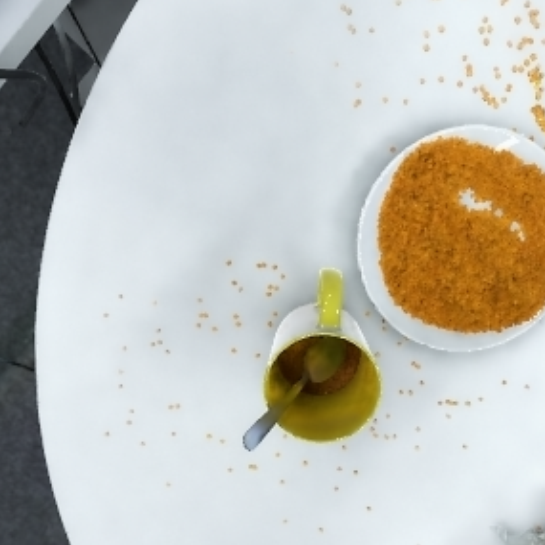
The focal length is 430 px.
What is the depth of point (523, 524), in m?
0.45
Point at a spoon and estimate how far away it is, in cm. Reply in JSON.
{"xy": [318, 356], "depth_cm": 36.8}
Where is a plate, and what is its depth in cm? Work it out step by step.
Location: (503, 138)
Edges: (392, 161), (544, 314)
Size in pixels = sqrt((544 - 392)^2 + (314 - 161)^2) = 216 px
Real size: about 18.9 cm
Depth = focal length * real size / size in pixels = 430 * 18.9 / 216 = 37.6 cm
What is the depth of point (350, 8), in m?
0.34
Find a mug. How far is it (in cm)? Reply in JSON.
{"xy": [358, 394], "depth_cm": 34.7}
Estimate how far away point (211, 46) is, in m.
0.34
